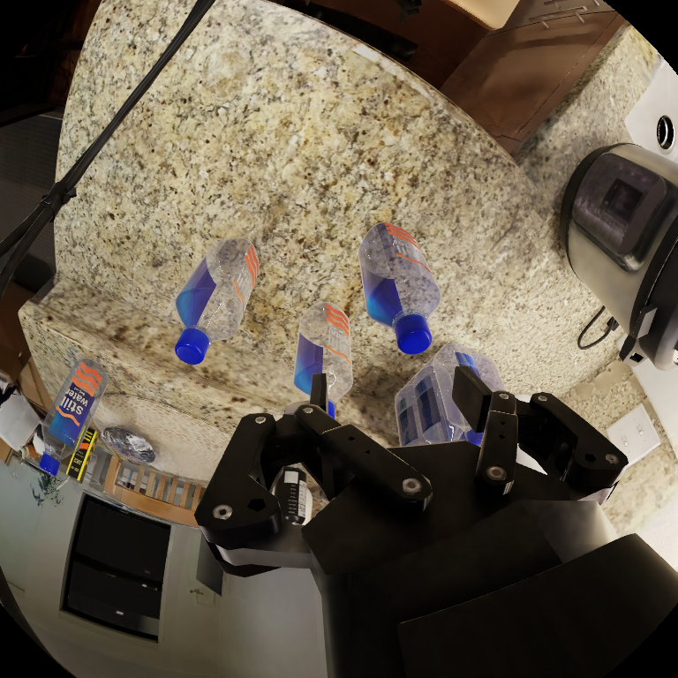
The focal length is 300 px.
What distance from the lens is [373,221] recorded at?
1.117 ft

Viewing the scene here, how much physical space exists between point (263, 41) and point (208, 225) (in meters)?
0.236

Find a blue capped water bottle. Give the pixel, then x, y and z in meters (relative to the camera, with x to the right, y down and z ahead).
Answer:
(234, 267), at (-0.110, -0.075, 0.293)

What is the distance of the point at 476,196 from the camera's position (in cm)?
31.1

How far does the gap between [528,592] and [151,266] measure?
481mm

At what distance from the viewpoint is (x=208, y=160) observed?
0.906 ft

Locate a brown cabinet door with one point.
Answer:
(490, 79)

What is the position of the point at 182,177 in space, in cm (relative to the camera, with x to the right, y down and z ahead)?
(-18.9, -19.6, 28.6)

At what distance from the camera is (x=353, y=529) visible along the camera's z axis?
2.53 inches

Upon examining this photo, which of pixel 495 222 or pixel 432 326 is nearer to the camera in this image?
pixel 495 222

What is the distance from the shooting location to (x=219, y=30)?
16.7 cm

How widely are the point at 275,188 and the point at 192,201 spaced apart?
110 mm

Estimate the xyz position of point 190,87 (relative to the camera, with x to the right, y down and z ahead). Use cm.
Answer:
(-16.2, -27.4, 21.1)

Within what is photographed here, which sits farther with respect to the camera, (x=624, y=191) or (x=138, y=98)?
(x=624, y=191)

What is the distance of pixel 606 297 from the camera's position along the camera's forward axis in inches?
10.00

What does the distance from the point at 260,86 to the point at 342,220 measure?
0.188 meters

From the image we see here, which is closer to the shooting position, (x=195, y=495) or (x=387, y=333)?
(x=387, y=333)

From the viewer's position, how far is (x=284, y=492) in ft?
1.706

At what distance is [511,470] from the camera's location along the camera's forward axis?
0.224 feet
